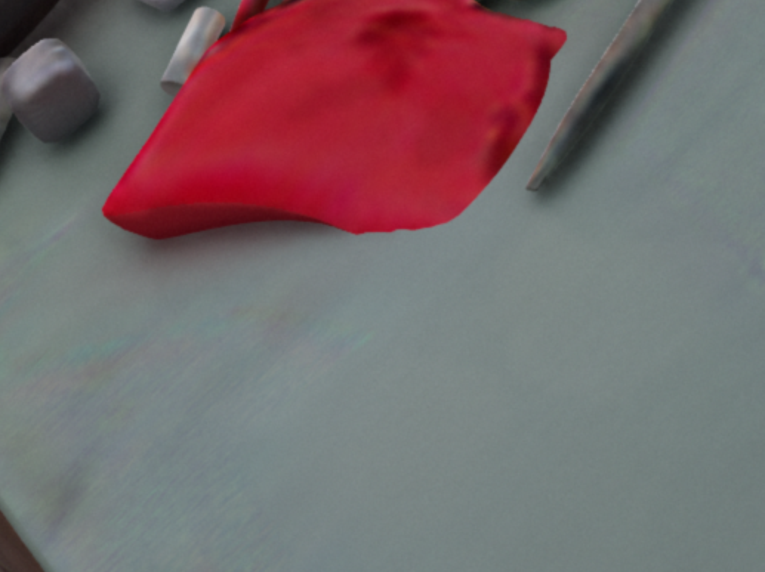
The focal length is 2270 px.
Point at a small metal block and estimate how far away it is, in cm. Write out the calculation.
Pixel: (36, 82)
Opposite edges: (20, 56), (79, 126)
Apparent size = sqrt((79 - 20)**2 + (126 - 56)**2) = 92 px
Physical size ~ 3.0 cm
Depth = focal length * physical size / apparent size = 2270 * 3.0 / 92 = 74.0 cm
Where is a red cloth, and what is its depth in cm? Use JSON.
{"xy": [341, 96], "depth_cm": 63.2}
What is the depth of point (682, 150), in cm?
55.6
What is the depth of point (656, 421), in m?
0.505
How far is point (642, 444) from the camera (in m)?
0.503
